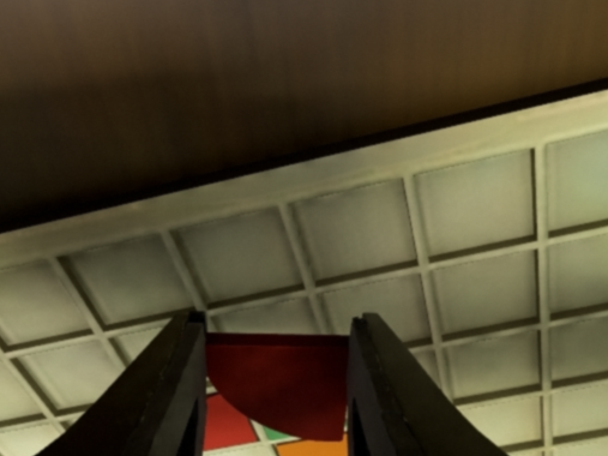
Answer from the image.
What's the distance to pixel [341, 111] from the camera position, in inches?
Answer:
4.9 inches
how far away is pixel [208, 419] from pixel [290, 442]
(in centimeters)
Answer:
2.8 centimeters
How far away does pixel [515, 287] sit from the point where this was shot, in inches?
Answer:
6.1 inches
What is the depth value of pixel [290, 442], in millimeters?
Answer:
185 millimeters
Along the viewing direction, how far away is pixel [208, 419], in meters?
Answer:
0.175 meters
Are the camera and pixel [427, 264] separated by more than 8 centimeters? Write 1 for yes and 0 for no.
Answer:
1
